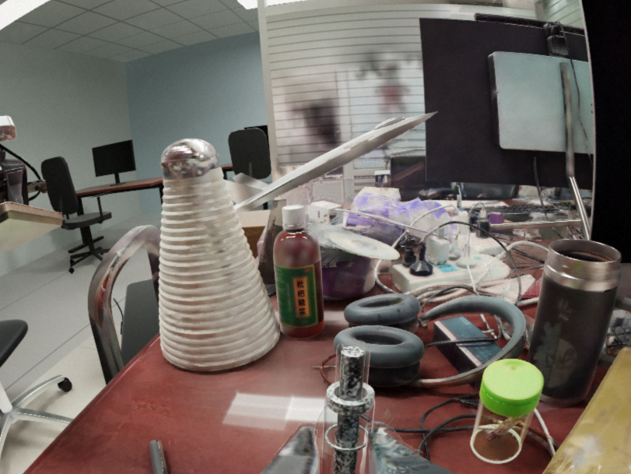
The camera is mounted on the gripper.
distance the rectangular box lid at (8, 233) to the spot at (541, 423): 54 centimeters
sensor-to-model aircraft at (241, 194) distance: 58 centimeters
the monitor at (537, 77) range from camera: 71 centimeters
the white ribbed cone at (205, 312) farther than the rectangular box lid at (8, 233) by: 12 centimeters
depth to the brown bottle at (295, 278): 46 centimeters
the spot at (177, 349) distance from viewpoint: 41 centimeters
